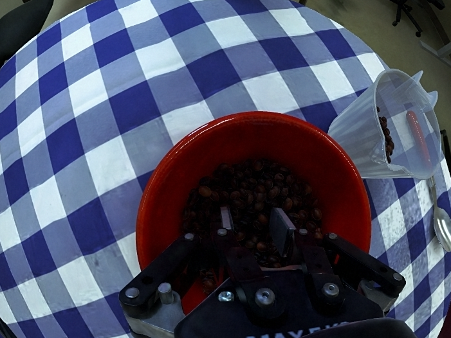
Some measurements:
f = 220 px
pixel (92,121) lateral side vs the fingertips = left
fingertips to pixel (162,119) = left by 73 mm / up by 73 mm / forward by 46 mm
